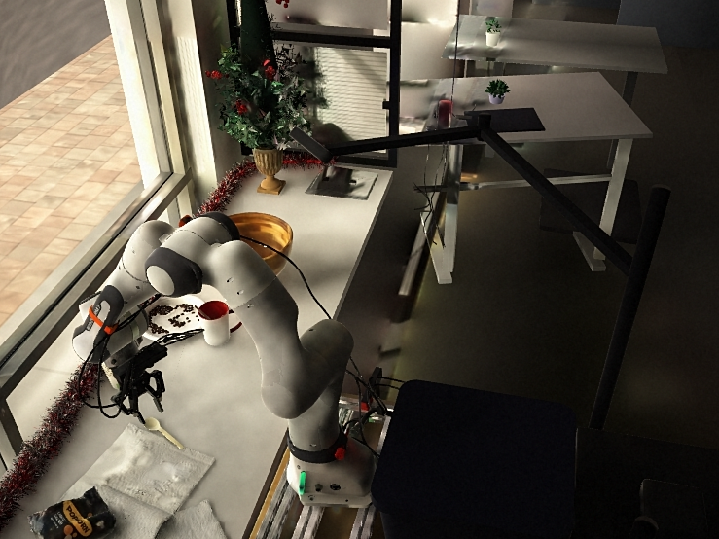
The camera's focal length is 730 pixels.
- 3D distance between the red silver tinsel garland located at [13, 487] and the black snack bag located at [56, 524] (feet): 0.6
- estimated depth of the red silver tinsel garland located at [13, 487] (feet): 5.7
- depth separation the surface at [431, 529] to the surface at [229, 407] (feet): 1.7
